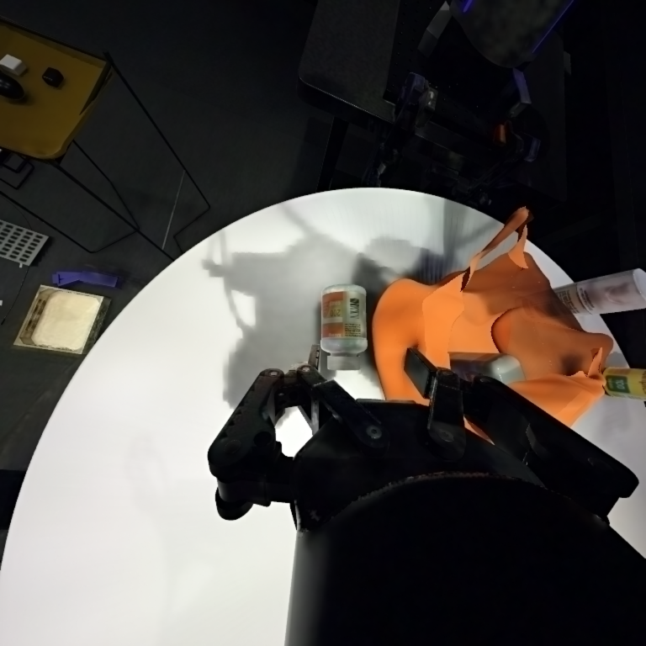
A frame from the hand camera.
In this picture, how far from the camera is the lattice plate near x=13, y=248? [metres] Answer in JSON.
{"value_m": 1.022}

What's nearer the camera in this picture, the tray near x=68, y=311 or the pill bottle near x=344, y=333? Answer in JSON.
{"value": "pill bottle"}

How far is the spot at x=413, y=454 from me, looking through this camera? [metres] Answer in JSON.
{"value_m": 0.070}

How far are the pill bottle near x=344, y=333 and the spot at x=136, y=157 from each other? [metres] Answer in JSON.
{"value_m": 1.870}

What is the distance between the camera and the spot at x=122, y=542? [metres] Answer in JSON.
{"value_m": 0.202}

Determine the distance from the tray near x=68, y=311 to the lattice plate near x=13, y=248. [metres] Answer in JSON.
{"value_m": 0.401}

